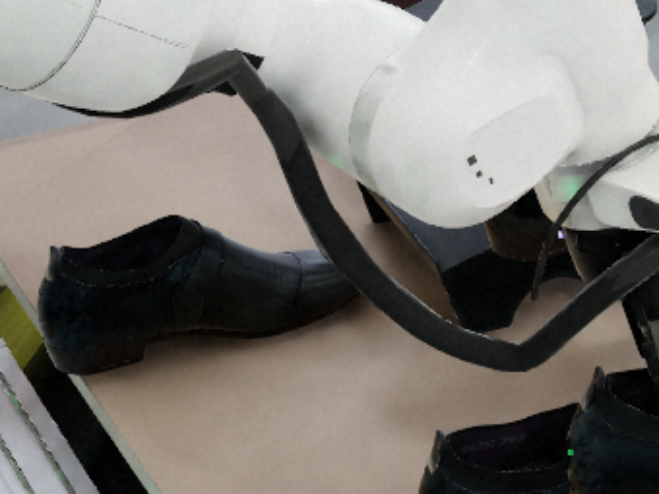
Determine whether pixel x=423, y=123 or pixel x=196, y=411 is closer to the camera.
pixel x=423, y=123

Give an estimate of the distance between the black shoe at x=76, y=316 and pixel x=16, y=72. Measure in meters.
0.76 metres

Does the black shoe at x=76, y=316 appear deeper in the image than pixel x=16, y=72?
yes

